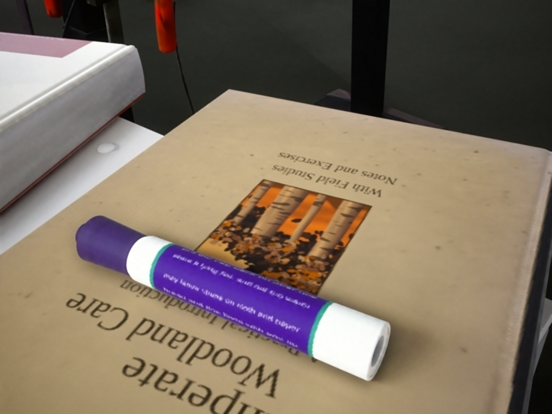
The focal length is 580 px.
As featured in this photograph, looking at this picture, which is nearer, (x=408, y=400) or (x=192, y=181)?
(x=408, y=400)

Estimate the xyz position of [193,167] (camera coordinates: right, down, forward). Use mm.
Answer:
(-40, -19, 282)

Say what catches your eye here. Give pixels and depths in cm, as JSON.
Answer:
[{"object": "purple marker", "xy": [283, 324], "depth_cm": 17.7}]

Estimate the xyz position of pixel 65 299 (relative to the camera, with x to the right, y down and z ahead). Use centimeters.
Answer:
(-7.5, 3.3, 20.8)

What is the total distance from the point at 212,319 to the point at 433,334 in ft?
0.24

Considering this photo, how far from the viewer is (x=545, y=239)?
23.2 cm

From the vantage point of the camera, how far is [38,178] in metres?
0.38

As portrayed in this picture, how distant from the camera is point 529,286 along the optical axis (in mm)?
209

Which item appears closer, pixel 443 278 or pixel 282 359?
pixel 282 359

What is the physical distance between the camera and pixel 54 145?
39.4cm

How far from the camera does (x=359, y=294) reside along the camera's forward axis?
0.21m

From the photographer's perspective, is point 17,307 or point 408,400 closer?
point 408,400

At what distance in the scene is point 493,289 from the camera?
20.8 centimetres

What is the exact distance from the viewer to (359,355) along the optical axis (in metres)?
0.17

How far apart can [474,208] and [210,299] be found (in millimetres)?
126

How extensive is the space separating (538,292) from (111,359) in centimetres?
14.8

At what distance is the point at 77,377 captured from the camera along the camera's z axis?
0.587 ft

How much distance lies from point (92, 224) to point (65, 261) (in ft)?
0.07
